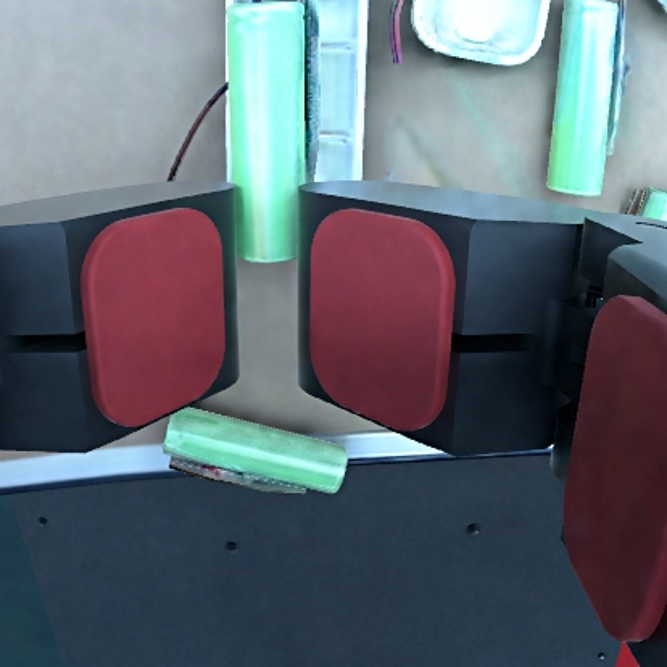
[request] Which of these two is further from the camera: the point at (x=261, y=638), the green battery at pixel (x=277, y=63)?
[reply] The point at (x=261, y=638)
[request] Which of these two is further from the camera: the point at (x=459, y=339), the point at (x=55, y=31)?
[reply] The point at (x=55, y=31)
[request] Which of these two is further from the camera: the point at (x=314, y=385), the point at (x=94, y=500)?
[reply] The point at (x=94, y=500)
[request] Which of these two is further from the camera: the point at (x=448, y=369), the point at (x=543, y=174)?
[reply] The point at (x=543, y=174)
